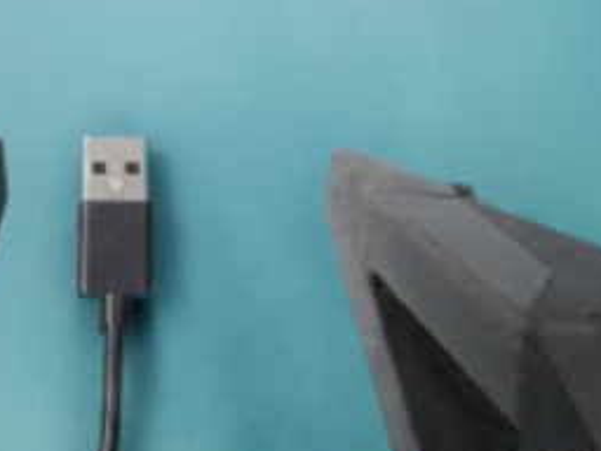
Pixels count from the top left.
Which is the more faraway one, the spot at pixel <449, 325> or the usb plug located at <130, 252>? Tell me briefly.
The farther one is the usb plug located at <130, 252>.
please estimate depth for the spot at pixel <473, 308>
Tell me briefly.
Its depth is about 4.3 inches.
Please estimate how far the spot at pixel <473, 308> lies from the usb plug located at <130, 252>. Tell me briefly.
Roughly 4.1 inches in a straight line.
